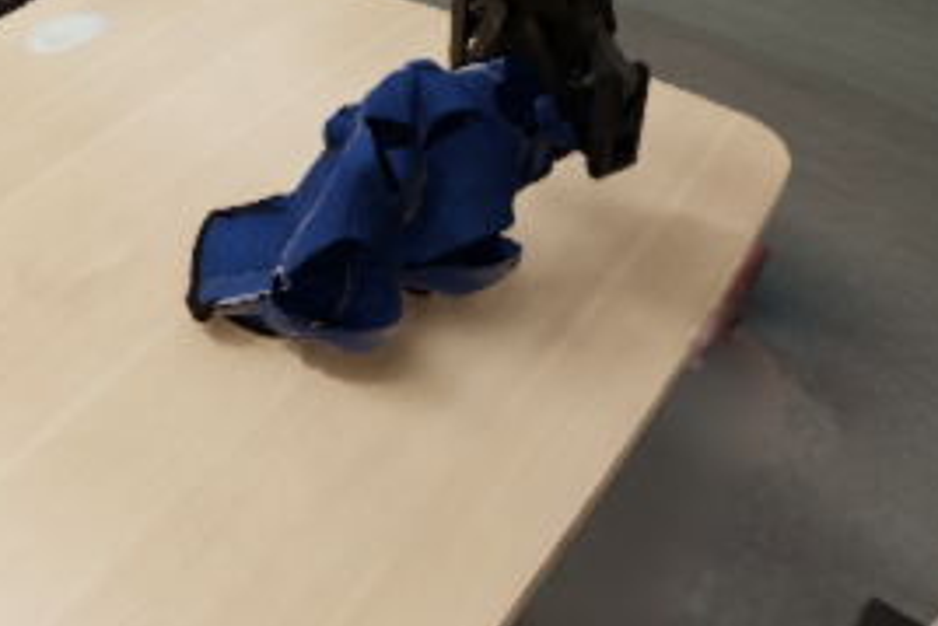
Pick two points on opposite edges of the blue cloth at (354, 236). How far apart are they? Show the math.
True span ≈ 19.9 cm
Opposite edges: (227, 321), (552, 104)
Span in pixels = √((552 − 227)² + (321 − 104)²) = 391 px
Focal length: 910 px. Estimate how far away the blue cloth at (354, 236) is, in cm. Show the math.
Distance = focal length × true span / span in pixels = 910 × 19.9 / 391 = 46.3 cm
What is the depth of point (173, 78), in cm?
68.5
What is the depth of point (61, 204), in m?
0.58
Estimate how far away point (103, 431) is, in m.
0.45
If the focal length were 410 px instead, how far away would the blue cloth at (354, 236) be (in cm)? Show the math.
Distance = focal length × true span / span in pixels = 410 × 19.9 / 391 = 20.9 cm
